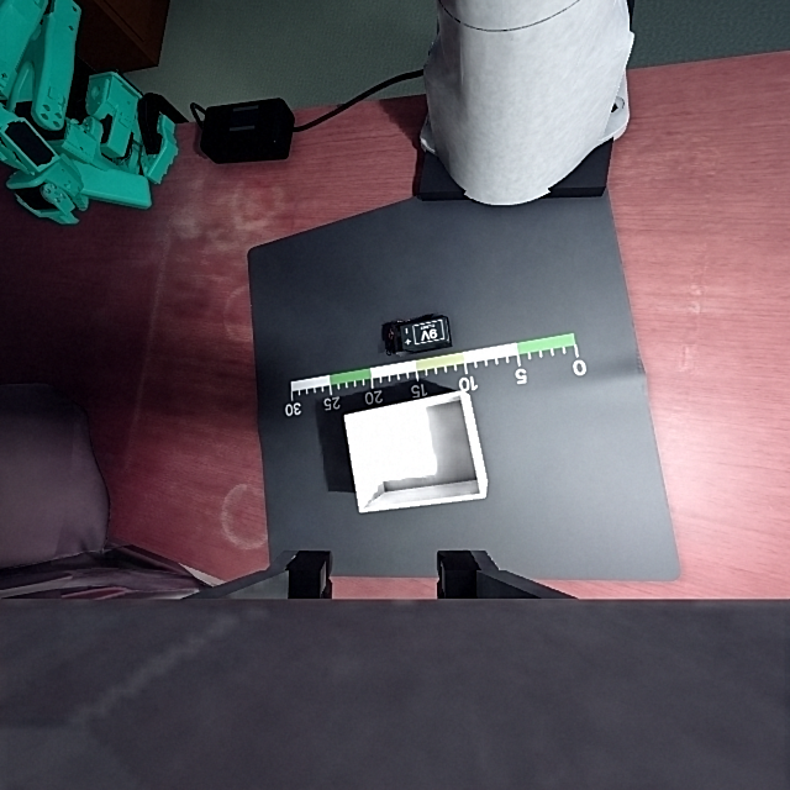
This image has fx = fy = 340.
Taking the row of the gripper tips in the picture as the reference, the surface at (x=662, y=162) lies above it.
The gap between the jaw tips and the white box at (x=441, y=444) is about 23.4 cm.
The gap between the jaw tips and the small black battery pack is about 25.5 cm.
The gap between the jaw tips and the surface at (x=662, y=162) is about 40.5 cm.
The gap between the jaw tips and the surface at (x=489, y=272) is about 30.6 cm.
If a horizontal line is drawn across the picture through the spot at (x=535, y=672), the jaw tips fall above it.
